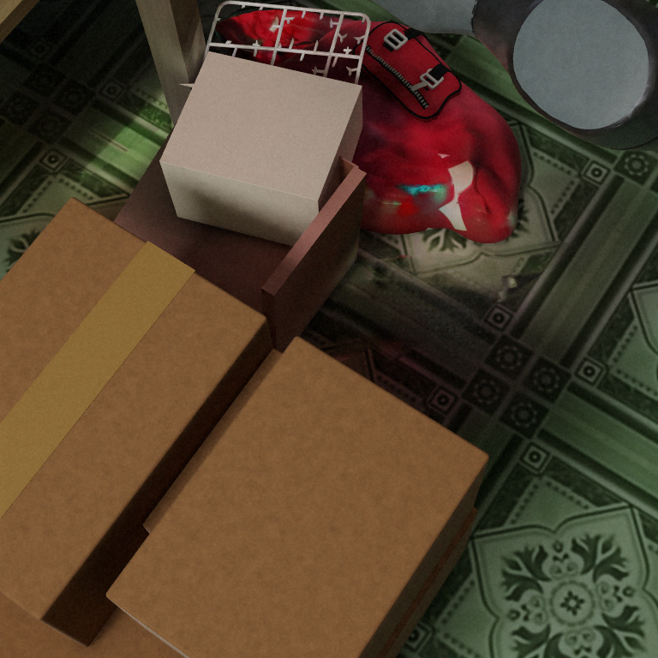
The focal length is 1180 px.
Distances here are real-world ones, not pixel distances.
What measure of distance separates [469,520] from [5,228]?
0.64m

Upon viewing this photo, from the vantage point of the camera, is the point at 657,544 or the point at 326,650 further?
the point at 657,544

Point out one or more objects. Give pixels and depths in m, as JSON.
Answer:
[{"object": "plain carton", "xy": [284, 164], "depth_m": 1.096}]

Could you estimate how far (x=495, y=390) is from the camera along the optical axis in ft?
4.03

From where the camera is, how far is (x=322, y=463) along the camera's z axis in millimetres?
866

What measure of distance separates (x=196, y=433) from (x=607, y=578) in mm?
468

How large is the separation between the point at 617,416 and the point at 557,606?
0.20 metres

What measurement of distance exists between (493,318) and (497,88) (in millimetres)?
289

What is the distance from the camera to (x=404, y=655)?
1132 millimetres

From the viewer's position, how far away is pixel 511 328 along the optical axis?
4.115ft

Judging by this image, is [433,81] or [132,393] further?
[433,81]

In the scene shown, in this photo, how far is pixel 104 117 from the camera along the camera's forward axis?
1.38 metres

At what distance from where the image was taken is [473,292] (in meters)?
1.27

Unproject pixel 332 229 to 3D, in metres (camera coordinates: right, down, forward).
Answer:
(0.004, -0.094, 1.114)

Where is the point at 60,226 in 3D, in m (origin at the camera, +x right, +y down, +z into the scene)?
(-0.217, -0.083, 0.957)

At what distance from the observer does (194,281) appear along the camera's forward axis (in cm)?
93.2

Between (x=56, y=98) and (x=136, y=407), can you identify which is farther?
(x=56, y=98)

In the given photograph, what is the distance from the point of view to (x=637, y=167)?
1.32 m
